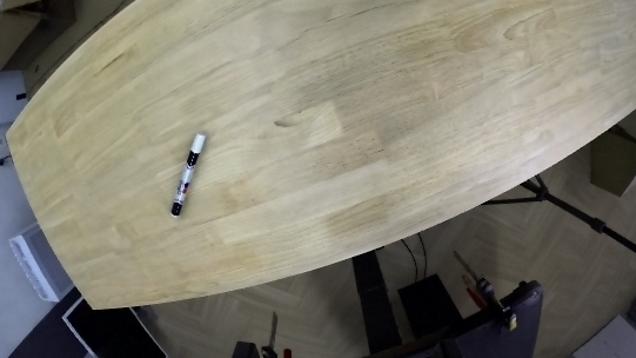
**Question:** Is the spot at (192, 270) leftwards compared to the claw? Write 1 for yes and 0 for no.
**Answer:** 1

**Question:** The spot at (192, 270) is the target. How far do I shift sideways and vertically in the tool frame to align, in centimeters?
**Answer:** To center the spot at (192, 270) on the tool axis, the gripper moves 25.5 cm left and 21.5 cm down.

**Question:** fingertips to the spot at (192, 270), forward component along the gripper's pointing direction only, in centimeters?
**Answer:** Along the tool axis, the spot at (192, 270) sits beyond the tool tip by 28.0 cm.

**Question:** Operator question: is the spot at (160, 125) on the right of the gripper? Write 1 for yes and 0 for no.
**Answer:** 0

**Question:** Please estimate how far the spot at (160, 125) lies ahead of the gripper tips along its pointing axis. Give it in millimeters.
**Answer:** Measured along the approach axis, the fingertips are short of the spot at (160, 125) by 288 mm.

